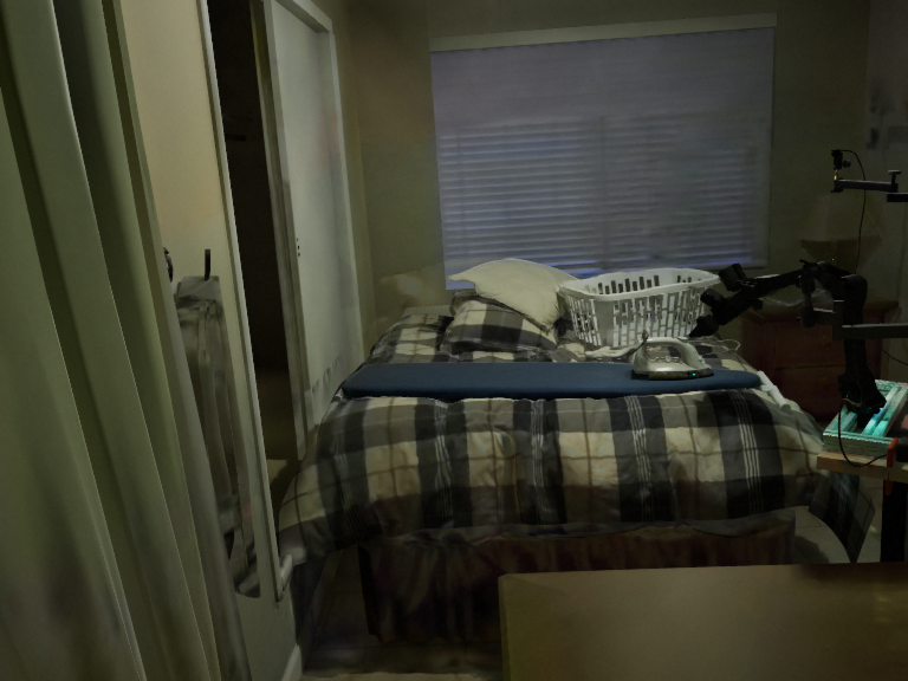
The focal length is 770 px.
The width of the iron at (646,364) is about 0.13 m.
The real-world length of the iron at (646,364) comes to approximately 0.22 m.
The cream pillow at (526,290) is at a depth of 3.14 m.
